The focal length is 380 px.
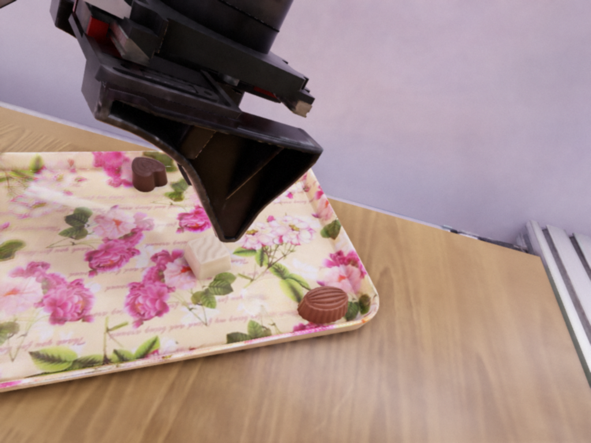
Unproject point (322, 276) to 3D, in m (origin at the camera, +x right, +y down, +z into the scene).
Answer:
(0.021, 0.043, 0.300)

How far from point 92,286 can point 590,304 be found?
40.9 centimetres

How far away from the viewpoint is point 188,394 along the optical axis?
0.222 metres

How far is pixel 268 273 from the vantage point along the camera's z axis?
0.293 metres

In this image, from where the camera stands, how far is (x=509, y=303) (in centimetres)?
32.3

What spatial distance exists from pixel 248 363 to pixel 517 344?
8.07 inches

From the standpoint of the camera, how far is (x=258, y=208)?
212 millimetres

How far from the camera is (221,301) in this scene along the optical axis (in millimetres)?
267

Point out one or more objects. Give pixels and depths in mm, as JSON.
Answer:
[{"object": "white square chocolate", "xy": [201, 254], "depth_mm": 274}, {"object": "dark chocolate", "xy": [147, 177], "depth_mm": 328}, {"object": "brown chocolate", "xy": [328, 310], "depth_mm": 262}]

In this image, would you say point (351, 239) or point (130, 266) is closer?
point (130, 266)

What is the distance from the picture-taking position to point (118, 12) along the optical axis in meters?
0.121

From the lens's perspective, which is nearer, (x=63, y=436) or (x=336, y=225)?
(x=63, y=436)

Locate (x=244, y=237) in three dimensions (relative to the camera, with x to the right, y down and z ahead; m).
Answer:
(-0.042, 0.013, 0.317)

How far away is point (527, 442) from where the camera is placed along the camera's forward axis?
23.7 cm

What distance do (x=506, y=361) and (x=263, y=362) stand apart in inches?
6.97

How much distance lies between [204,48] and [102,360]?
7.25 inches

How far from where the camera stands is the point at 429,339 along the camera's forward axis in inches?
11.06

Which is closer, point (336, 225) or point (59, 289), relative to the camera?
point (59, 289)
